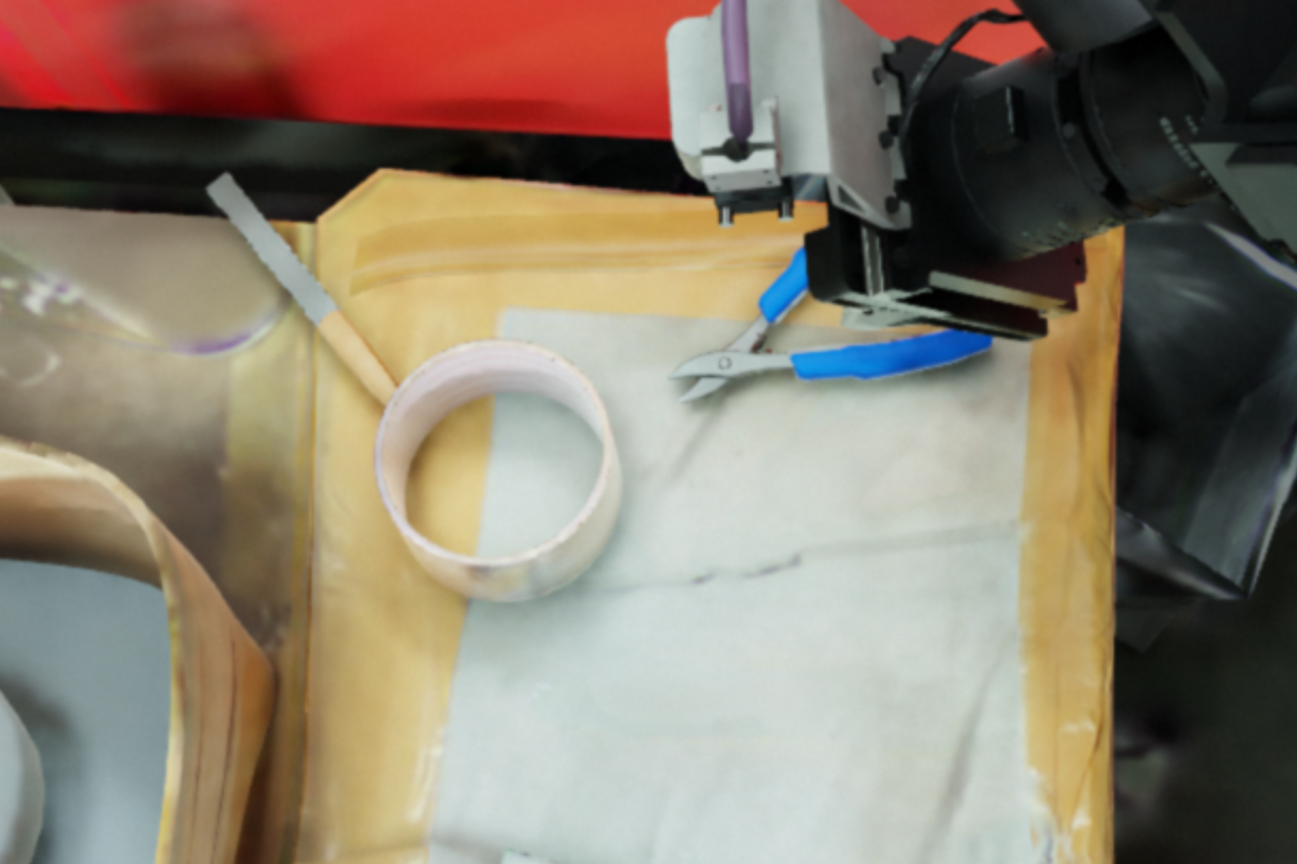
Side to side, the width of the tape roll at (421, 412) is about 3.4 inches.
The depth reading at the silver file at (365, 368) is 32.5 inches.
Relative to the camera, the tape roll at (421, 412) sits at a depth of 31.8 inches.
